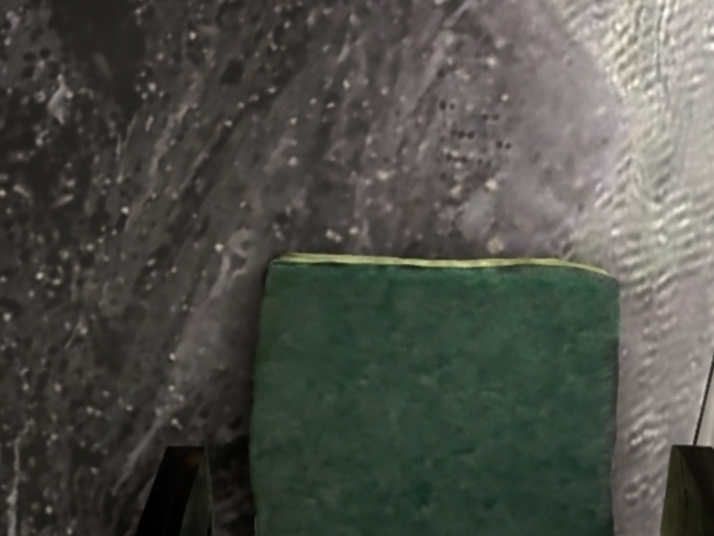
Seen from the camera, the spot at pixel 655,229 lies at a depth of 20 cm.
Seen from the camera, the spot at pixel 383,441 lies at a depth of 18 cm.
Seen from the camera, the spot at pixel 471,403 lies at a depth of 18 cm.
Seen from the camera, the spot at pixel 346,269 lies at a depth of 18 cm.
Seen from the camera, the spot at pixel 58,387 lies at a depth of 20 cm.
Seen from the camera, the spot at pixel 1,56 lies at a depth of 20 cm.
